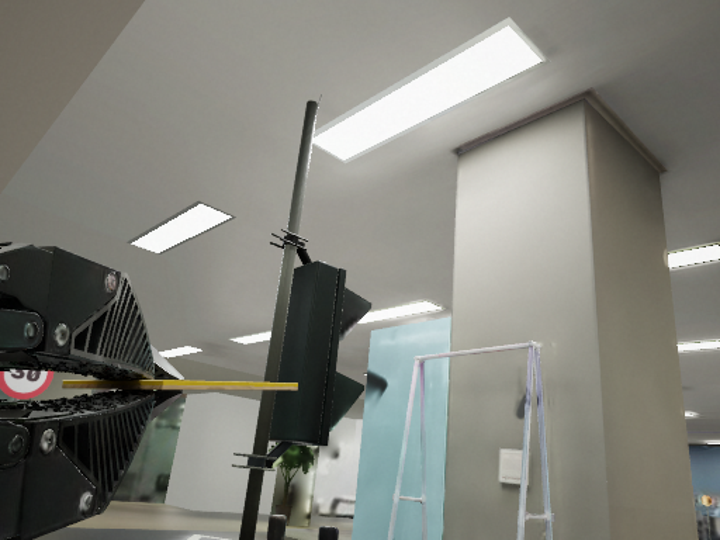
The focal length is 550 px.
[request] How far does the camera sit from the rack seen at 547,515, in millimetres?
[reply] I'd estimate 1779 millimetres.
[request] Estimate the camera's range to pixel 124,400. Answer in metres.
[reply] Roughly 0.169 metres from the viewpoint.
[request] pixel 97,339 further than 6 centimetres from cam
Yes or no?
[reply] Yes
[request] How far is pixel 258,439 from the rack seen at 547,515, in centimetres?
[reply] That's roughly 101.8 centimetres.
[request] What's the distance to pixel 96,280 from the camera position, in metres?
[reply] Looks like 0.144 metres.
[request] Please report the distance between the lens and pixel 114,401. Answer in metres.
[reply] The camera is 0.168 metres from pixel 114,401.
